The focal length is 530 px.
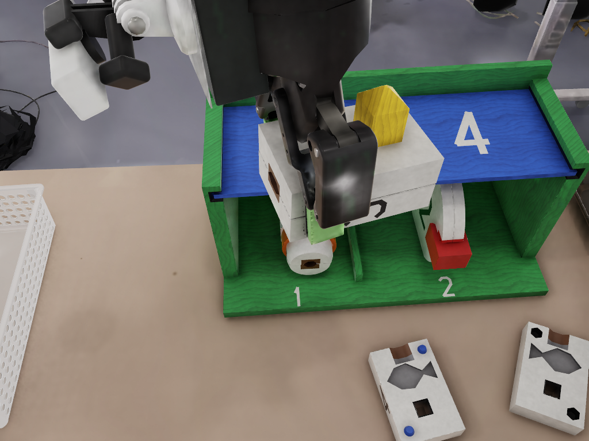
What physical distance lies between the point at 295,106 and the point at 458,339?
0.437 meters

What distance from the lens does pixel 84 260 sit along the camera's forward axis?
2.251 feet

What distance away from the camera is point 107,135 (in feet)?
6.966

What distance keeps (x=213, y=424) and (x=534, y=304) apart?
1.298 ft

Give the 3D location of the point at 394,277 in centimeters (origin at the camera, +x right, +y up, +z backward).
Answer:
(12.2, -6.9, -64.7)

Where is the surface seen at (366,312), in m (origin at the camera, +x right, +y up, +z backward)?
(0.085, -0.109, -0.633)

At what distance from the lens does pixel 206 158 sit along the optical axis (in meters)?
0.539

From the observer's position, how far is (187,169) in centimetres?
77.8

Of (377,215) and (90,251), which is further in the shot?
(90,251)

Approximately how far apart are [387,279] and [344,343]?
95 mm

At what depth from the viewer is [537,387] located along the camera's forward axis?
55.2cm

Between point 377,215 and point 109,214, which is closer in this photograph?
point 377,215

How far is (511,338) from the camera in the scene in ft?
2.000

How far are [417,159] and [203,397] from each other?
1.247ft

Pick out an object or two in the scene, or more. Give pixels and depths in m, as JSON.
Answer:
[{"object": "white rectangular block", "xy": [424, 383], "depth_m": 0.557}, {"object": "off-white rectangular block", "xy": [395, 199], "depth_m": 0.343}]

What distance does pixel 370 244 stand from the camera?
677 millimetres

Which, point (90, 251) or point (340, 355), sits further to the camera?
point (90, 251)

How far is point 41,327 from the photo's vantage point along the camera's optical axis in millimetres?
630
